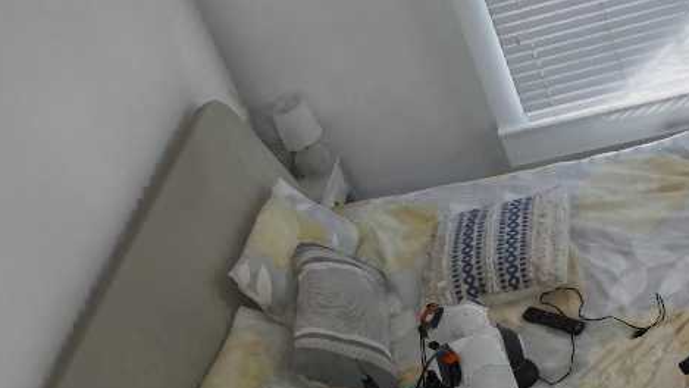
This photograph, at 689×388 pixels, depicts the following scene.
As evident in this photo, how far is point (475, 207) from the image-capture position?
13.681ft

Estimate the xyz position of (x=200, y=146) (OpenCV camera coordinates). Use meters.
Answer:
(-0.494, -0.164, 4.085)

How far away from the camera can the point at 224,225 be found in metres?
3.99

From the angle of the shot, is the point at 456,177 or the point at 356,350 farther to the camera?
the point at 456,177

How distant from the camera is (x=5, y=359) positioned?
119.45 inches

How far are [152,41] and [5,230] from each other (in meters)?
1.22

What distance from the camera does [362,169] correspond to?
4.92m

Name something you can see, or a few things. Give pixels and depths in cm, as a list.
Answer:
- blue patterned pillow [510,232]: 379.0 cm
- gray striped pillow [341,331]: 360.3 cm
- table lamp [310,162]: 472.7 cm
- black remote control [532,318]: 357.8 cm
- floral pillow [268,266]: 382.9 cm

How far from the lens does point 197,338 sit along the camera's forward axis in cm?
362.7

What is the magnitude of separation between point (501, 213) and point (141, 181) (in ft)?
3.88

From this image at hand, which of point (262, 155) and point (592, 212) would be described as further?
point (262, 155)

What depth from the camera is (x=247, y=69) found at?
4.72 metres

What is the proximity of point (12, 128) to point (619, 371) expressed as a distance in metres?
1.80

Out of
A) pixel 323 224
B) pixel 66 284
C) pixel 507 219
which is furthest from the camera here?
pixel 323 224

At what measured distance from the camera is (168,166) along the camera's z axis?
3.94 m

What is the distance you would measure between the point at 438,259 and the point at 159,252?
0.89 m

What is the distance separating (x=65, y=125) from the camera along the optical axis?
3.53 meters

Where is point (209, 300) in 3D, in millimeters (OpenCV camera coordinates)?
(-425, 335, 3754)
